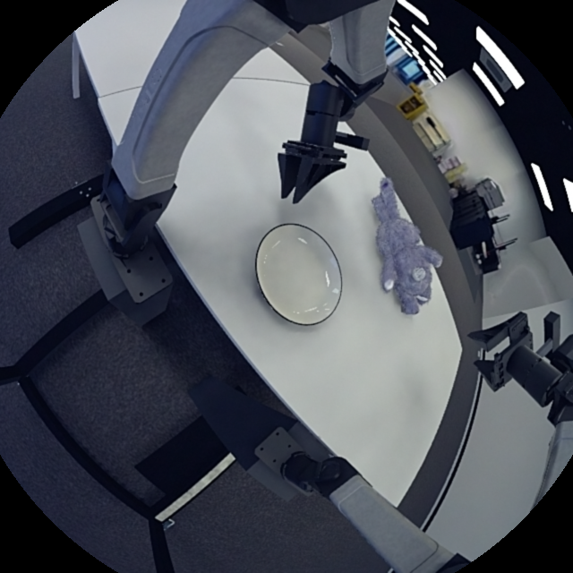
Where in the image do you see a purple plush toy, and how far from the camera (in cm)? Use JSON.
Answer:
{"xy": [396, 237], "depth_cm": 51.1}

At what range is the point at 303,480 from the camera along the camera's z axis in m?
0.27

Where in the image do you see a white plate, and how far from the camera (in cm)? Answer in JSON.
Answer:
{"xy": [298, 294], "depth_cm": 40.1}

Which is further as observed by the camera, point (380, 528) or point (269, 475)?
point (269, 475)

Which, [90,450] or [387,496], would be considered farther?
[90,450]

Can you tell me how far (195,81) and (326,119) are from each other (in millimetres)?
244

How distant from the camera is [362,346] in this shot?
0.47 m

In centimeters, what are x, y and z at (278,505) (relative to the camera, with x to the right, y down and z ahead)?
(-4.6, 132.6, 93.5)

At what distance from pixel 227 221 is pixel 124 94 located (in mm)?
416

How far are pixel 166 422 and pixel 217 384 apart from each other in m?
0.36

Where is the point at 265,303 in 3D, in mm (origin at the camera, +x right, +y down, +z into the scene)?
(-34, 27, 373)

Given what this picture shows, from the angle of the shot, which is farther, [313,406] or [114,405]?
[114,405]

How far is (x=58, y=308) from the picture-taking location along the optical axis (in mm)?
646

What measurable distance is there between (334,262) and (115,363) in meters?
0.96

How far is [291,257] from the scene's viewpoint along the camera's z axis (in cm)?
41.0

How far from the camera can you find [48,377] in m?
0.55

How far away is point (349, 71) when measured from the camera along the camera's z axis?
7.65 inches

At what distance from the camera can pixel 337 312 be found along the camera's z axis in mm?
455

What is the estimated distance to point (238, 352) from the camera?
42.43 inches
